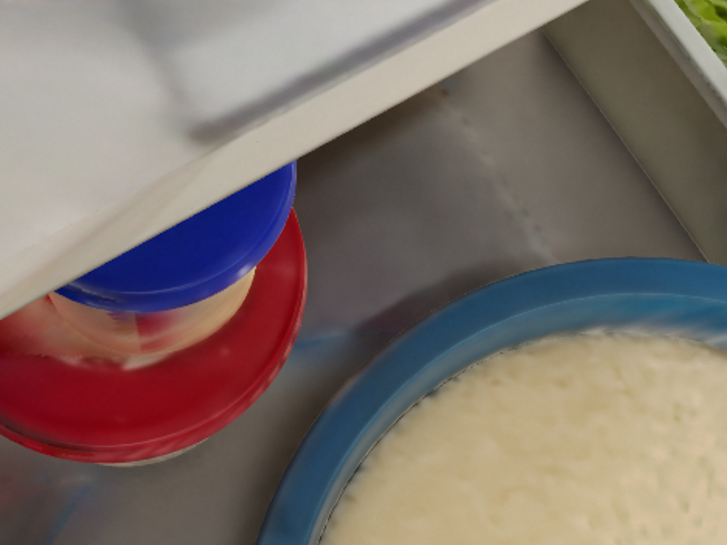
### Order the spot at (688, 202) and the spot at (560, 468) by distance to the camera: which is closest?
the spot at (560, 468)

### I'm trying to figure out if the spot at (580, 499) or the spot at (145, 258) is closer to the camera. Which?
the spot at (145, 258)

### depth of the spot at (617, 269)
46.6 cm

